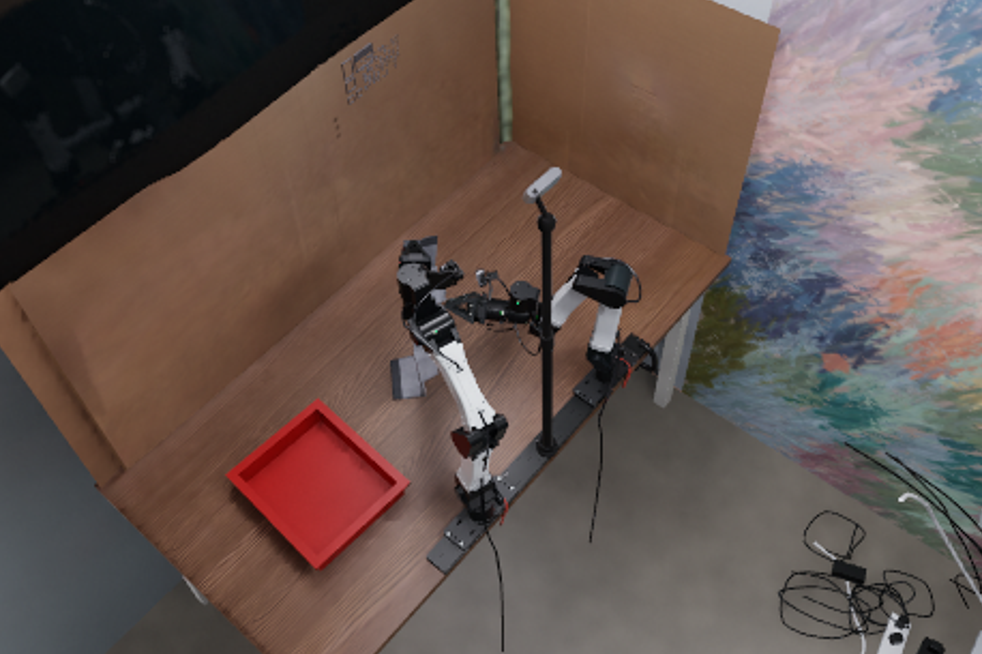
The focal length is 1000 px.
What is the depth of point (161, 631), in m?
3.05
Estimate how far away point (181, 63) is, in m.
2.09
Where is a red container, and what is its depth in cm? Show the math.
Pixel: (337, 472)
Opposite edges: (273, 525), (362, 439)
Size in the image = sqrt((362 - 273)^2 + (525 - 439)^2) = 124 px
True size ≈ 29.6 cm
Distance from the camera = focal length * true size / size in the image = 1000 * 29.6 / 124 = 238.7 cm
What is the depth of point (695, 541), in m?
3.10
